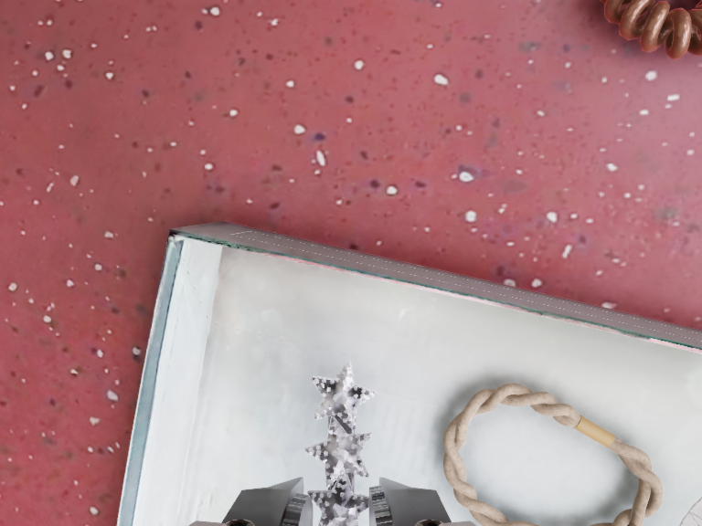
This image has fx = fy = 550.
Could you estimate how far the brown braided hair tie @ column 456, row 435 is from the fingertips of the gripper, in centimetres? Roughly is fine. 4
